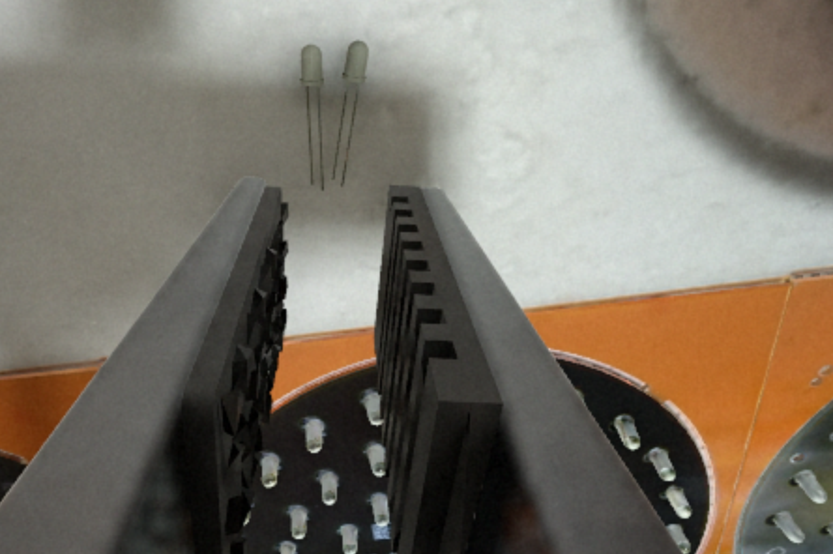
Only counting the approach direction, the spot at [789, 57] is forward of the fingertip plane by 2.4 inches.
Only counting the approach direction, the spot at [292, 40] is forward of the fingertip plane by 2.4 inches.
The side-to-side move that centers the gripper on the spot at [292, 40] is 0.4 inches left.
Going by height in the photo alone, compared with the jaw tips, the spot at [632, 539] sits lower.
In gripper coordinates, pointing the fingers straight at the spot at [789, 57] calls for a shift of 4.1 inches right and 0.8 inches up.
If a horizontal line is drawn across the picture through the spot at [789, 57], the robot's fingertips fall below it.
